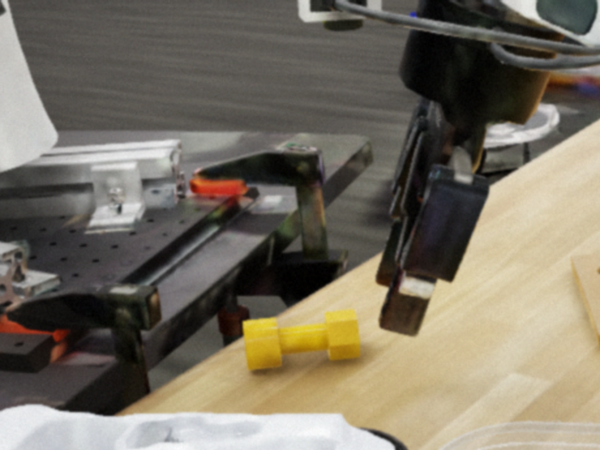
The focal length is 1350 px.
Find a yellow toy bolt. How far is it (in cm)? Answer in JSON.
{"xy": [326, 334], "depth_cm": 78.6}
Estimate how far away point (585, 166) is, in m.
1.071
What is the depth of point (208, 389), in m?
0.775
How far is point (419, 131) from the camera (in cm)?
70.2
